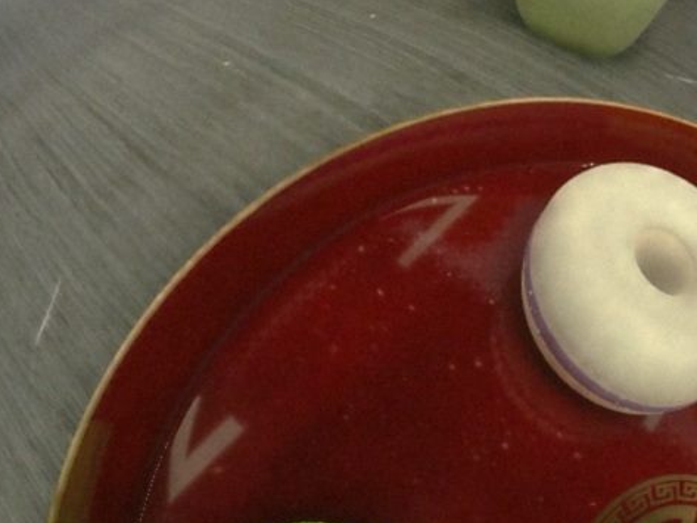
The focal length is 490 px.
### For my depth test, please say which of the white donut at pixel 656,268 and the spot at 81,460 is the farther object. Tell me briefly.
The white donut at pixel 656,268.

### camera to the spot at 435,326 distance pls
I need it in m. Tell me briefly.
0.129 m.

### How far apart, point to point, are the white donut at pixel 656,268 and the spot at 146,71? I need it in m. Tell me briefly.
Roughly 0.213 m in a straight line.

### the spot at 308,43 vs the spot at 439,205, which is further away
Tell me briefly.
I think the spot at 308,43.

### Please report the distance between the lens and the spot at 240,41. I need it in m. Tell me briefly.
Depth: 0.206 m.

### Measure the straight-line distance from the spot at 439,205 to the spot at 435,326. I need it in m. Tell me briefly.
Just about 0.041 m.

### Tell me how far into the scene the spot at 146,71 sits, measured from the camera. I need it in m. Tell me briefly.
Somewhere near 0.198 m.

